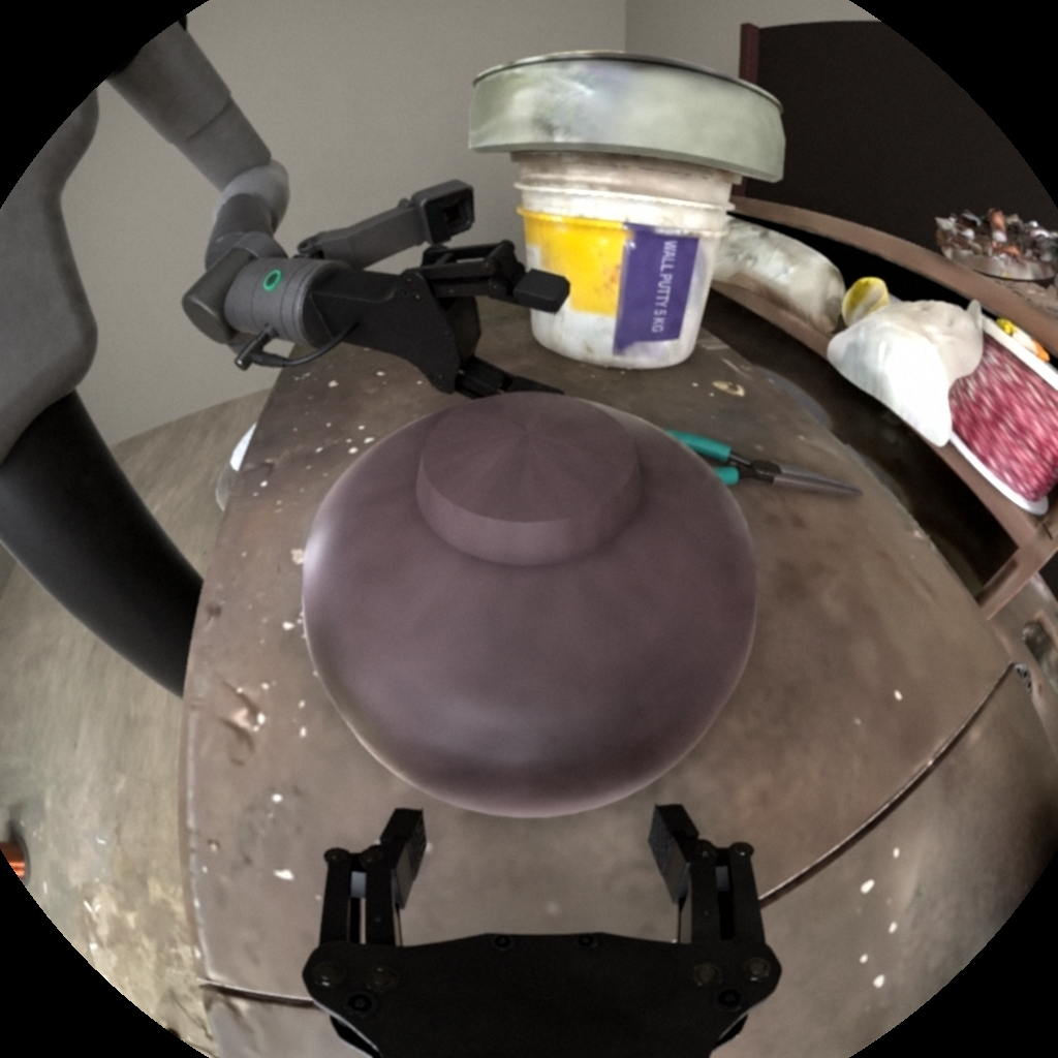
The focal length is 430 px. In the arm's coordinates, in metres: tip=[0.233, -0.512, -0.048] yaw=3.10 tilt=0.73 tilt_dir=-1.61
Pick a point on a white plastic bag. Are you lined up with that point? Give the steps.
White plastic bag: pixel (888, 331)
Going straight down, the gripper lands at: (537, 829)
Error right in the picture ≈ 0.226 m
Error up in the picture ≈ 0.209 m
Picture right, in the arm's axes = (cos(yaw), sin(yaw)) = (cos(3.10), sin(3.10)) = (-0.999, 0.042)
Picture up, in the arm's axes = (-sin(yaw), cos(yaw)) = (-0.042, -0.999)
Move = error right * picture right + error up * picture up = 0.226 * (-0.999, 0.042) + 0.209 * (-0.042, -0.999) = (-0.235, -0.199) m
Goal = tip + move = (0.233, -0.512) + (-0.235, -0.199) = (-0.002, -0.711) m
Length of the move = sqrt((-0.235)^2 + (-0.199)^2) = 0.308 m
Lined up (within 0.02 m)? 0.308 >= 0.02, so no
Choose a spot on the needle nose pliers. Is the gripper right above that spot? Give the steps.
Needle nose pliers: pixel (809, 480)
Going straight down, the gripper lands at: (537, 829)
Error right in the picture ≈ 0.190 m
Error up in the picture ≈ 0.184 m
Picture right, in the arm's axes = (cos(yaw), sin(yaw)) = (cos(3.10), sin(3.10)) = (-0.999, 0.042)
Picture up, in the arm's axes = (-sin(yaw), cos(yaw)) = (-0.042, -0.999)
Move = error right * picture right + error up * picture up = 0.190 * (-0.999, 0.042) + 0.184 * (-0.042, -0.999) = (-0.198, -0.176) m
Goal = tip + move = (0.233, -0.512) + (-0.198, -0.176) = (0.035, -0.688) m
Length of the move = sqrt((-0.198)^2 + (-0.176)^2) = 0.265 m
Lined up (within 0.02 m)? 0.265 >= 0.02, so no
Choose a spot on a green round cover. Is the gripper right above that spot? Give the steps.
Green round cover: pixel (656, 111)
Going straight down, the gripper lands at: (537, 829)
Error right in the picture ≈ 0.075 m
Error up in the picture ≈ 0.288 m
Picture right, in the arm's axes = (cos(yaw), sin(yaw)) = (cos(3.10), sin(3.10)) = (-0.999, 0.042)
Picture up, in the arm's axes = (-sin(yaw), cos(yaw)) = (-0.042, -0.999)
Move = error right * picture right + error up * picture up = 0.075 * (-0.999, 0.042) + 0.288 * (-0.042, -0.999) = (-0.087, -0.285) m
Goal = tip + move = (0.233, -0.512) + (-0.087, -0.285) = (0.146, -0.797) m
Length of the move = sqrt((-0.087)^2 + (-0.285)^2) = 0.298 m
Lined up (within 0.02 m)? 0.298 >= 0.02, so no
